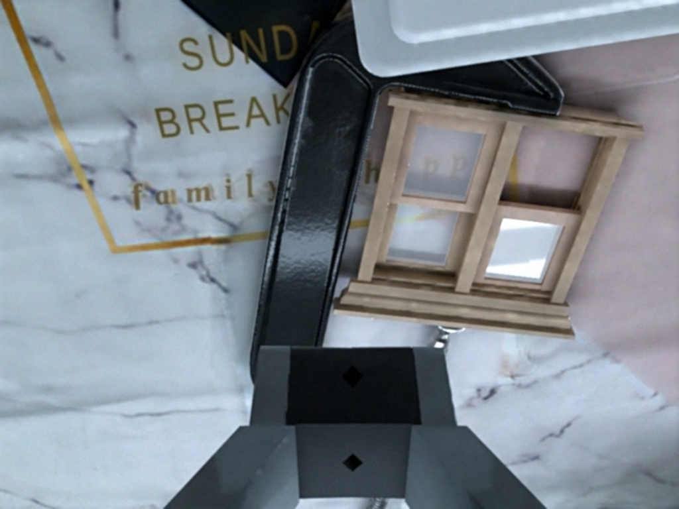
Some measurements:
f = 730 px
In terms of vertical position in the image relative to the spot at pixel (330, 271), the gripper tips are further down.
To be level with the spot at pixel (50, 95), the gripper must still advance 11.3 inches.
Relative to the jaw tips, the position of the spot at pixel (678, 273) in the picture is higher.
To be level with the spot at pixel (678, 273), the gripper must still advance 11.2 inches.
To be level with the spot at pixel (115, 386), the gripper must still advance 10.7 inches.
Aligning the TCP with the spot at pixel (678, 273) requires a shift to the right.
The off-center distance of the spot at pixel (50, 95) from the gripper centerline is 6.4 inches to the left.
